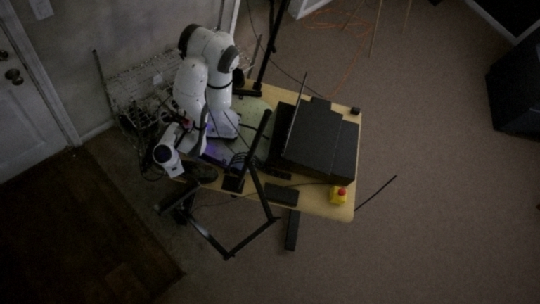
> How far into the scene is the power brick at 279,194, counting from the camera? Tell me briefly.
Approximately 1.84 metres.
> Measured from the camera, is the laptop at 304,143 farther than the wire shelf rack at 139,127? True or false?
False
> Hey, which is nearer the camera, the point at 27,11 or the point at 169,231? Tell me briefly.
It's the point at 27,11.
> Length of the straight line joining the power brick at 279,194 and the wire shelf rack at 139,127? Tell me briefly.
About 0.96 metres.
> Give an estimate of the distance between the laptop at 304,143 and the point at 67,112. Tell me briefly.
They're about 1.52 metres apart.
